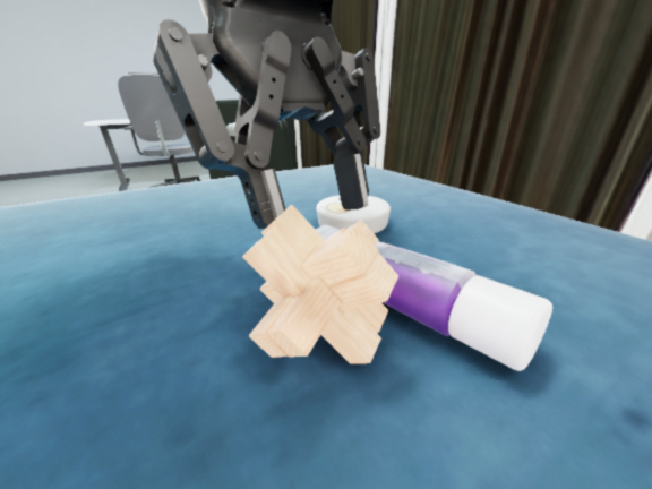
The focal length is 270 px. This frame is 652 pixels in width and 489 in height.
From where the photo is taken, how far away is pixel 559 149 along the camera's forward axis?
403 mm

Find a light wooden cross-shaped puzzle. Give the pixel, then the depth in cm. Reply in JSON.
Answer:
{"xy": [348, 307], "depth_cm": 11.3}

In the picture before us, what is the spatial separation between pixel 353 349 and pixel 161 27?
158 mm

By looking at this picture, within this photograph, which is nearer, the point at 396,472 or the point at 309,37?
the point at 396,472

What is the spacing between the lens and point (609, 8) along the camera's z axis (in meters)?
0.33

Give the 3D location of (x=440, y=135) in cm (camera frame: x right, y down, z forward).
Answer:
(23.7, -22.3, 57.2)

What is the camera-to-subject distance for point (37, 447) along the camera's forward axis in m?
0.10

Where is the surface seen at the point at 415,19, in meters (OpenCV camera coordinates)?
(0.180, -0.448, 0.562)

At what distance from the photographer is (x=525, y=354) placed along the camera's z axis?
0.344 feet

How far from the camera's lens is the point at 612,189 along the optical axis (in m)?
0.36

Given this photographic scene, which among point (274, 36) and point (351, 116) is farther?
point (351, 116)

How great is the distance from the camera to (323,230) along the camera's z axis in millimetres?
232

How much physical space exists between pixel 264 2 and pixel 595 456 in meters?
0.24

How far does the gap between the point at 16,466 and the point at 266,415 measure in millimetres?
84

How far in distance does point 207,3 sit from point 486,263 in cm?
23.1

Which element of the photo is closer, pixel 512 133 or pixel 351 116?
pixel 351 116

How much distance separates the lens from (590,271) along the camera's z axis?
0.623 ft

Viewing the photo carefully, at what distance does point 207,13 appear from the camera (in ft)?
0.47
